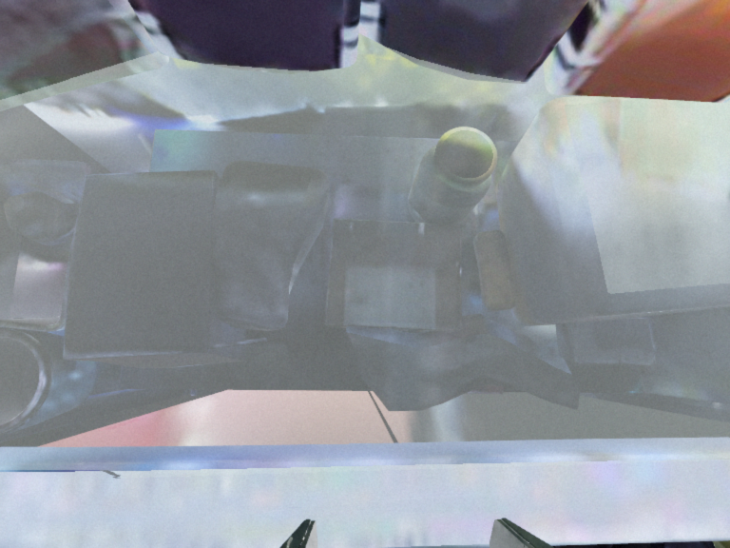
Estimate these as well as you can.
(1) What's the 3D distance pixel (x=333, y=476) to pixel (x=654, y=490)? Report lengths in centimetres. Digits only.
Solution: 17.5
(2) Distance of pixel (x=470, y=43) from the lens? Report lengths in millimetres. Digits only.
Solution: 230
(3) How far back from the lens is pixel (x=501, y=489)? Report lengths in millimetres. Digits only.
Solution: 202
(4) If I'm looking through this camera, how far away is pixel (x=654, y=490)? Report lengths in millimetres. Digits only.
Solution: 205
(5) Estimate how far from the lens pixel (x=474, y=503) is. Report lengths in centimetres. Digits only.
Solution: 20.0
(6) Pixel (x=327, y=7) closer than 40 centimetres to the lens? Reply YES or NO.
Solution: YES
